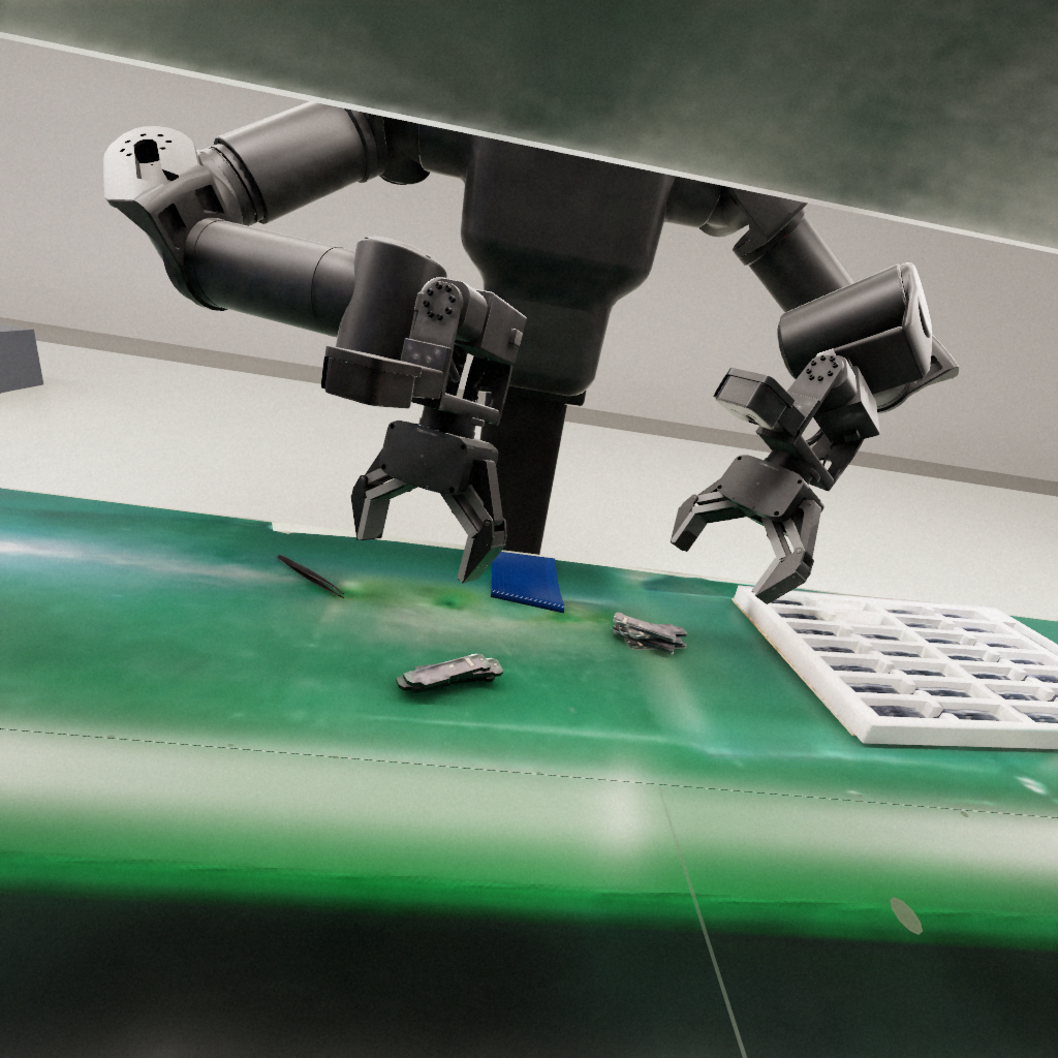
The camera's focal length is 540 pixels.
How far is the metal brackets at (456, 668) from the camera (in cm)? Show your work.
True size ≈ 7.7 cm
Edge pixels: (406, 682), (487, 660)
Apparent size = √((487 - 406)² + (682 - 660)²) = 84 px
Distance from the camera = focal length · true size / apparent size = 540 · 7.7 / 84 = 49.5 cm
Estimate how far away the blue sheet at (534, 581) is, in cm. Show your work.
True size ≈ 8.7 cm
Edge pixels: (491, 576), (558, 585)
Apparent size = √((558 - 491)² + (585 - 576)²) = 68 px
Distance from the camera = focal length · true size / apparent size = 540 · 8.7 / 68 = 69.1 cm
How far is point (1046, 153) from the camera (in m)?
0.17
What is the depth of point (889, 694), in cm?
55.2
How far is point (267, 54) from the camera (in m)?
0.21
